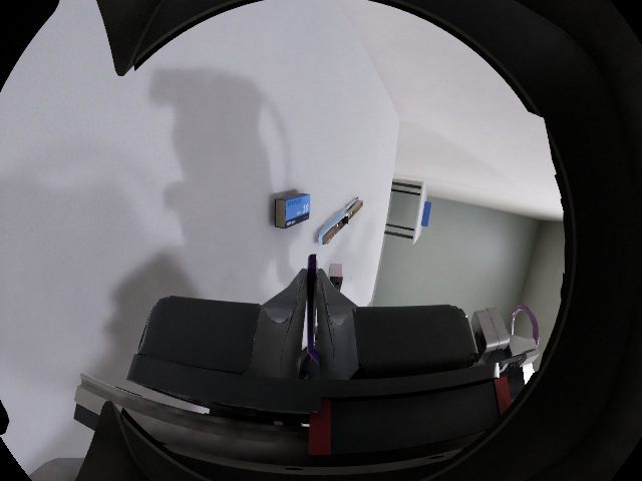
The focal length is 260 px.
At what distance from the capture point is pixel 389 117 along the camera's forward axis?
62.3 cm

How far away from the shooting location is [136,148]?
11.4 centimetres

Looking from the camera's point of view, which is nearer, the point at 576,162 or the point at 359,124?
the point at 576,162

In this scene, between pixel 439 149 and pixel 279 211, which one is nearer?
pixel 279 211

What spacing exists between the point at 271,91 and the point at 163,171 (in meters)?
0.128

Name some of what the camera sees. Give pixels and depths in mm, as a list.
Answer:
- blue staple box (300, 206): 271 mm
- light blue stapler (326, 232): 357 mm

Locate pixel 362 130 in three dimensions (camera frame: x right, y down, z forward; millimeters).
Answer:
(77, -203, 446)

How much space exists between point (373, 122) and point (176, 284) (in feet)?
1.599

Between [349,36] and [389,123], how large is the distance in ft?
1.134

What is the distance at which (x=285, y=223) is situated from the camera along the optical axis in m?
0.251

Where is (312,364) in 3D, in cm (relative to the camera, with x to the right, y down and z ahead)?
(-1.3, 19.5, 37.6)

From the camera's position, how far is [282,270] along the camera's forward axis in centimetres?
29.1

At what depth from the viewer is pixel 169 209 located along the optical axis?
0.477 ft

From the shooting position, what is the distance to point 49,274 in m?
0.078

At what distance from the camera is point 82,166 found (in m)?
0.087

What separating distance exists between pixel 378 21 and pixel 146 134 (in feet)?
1.238

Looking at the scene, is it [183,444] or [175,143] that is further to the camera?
[175,143]

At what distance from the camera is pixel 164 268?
149 millimetres
